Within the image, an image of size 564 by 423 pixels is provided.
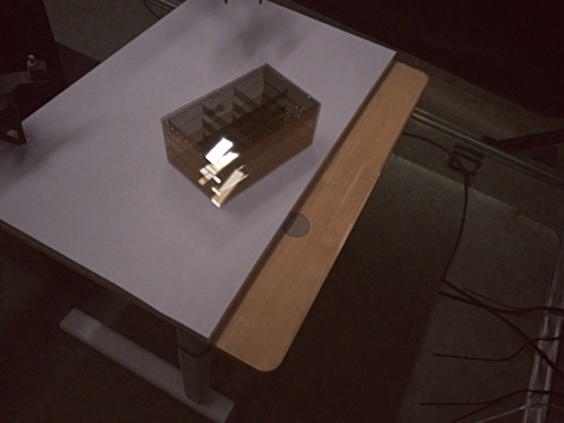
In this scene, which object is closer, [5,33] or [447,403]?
[5,33]

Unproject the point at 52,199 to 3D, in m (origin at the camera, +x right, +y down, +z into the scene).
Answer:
(-0.365, -0.019, 0.756)

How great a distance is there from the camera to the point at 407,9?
181.3cm

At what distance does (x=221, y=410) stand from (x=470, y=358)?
0.692 m

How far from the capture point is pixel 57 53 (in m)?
1.188

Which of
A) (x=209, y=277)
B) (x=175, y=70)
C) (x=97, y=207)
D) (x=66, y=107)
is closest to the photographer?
(x=209, y=277)

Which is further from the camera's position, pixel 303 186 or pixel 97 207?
pixel 303 186

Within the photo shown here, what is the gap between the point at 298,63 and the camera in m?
1.043

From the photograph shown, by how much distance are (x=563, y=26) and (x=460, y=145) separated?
505 millimetres

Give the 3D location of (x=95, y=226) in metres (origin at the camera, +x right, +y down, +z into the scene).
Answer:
(-0.288, 0.023, 0.735)

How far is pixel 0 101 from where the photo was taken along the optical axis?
0.718 meters

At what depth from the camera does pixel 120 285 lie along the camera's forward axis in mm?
682

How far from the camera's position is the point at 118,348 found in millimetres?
1183

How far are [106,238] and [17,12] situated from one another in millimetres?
684

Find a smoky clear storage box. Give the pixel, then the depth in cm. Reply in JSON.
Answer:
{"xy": [264, 139], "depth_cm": 75.0}

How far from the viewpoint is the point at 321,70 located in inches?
40.87

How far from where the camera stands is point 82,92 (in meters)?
0.909

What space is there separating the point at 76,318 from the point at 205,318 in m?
0.702
